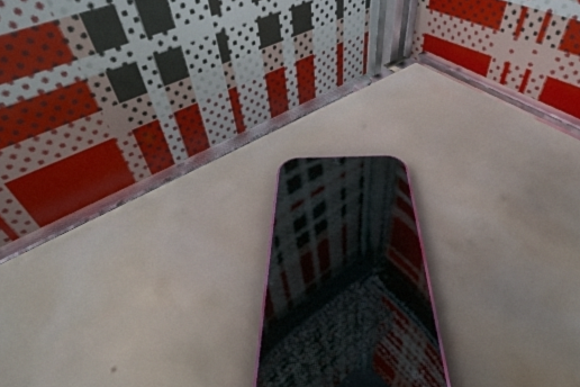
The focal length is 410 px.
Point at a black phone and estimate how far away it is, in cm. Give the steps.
Location: (336, 309)
Opposite edges: (262, 307), (435, 307)
Size in the image = 435 - 262 = 173 px
Real size ≈ 7.1 cm
Depth = focal length × real size / size in the image = 410 × 7.1 / 173 = 16.8 cm
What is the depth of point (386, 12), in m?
0.345
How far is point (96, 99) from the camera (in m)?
0.251
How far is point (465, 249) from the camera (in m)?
0.197
